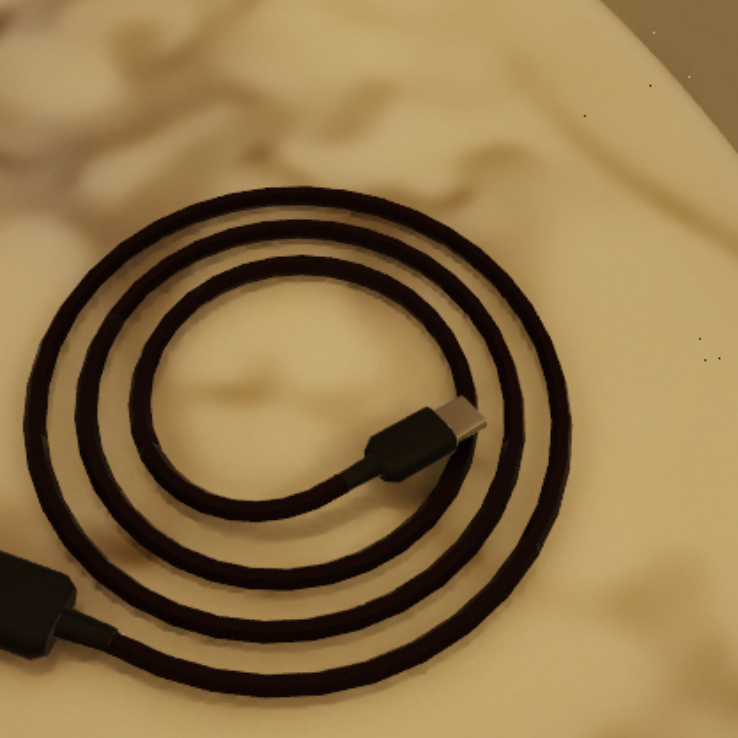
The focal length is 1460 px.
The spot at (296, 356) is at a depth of twenty-nine centimetres.
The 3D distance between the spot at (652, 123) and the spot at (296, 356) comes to twelve centimetres.
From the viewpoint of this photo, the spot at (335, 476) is twenty-six centimetres away.
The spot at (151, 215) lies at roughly thirty-one centimetres from the camera.
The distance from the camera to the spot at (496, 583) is twenty-five centimetres.
